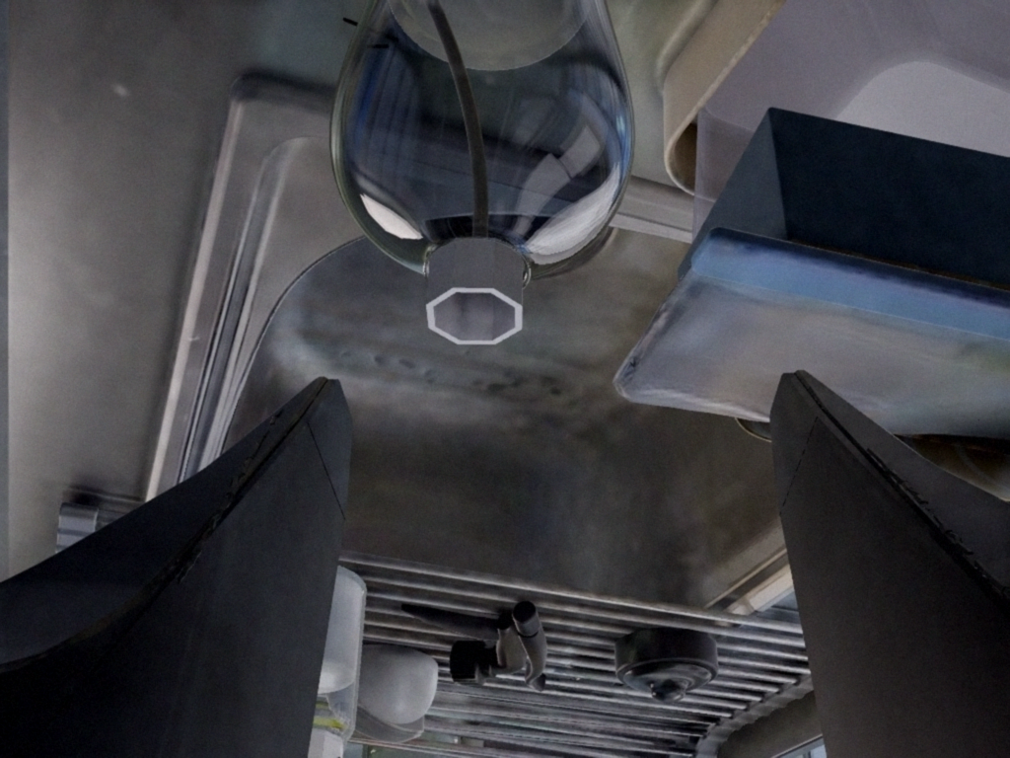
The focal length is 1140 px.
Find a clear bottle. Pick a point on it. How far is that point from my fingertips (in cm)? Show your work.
Where the fingertips would meet: at (556, 363), depth ≈ 14.4 cm
Clear bottle: at (533, 149), depth ≈ 23.4 cm
Ahead = object depth − fingertip depth = 23.4 − 14.4 = 9.0 cm
Right of the fingertips ≈ -0.1 cm
Down from the fingertips ≈ -4.5 cm
Distance = √(ahead² + right² + down²) = √(9.0² + (-0.1)² + (-4.5)²) = 10.1 cm
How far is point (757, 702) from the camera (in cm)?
78.1
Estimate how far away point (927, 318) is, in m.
0.231
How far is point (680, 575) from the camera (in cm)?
71.1
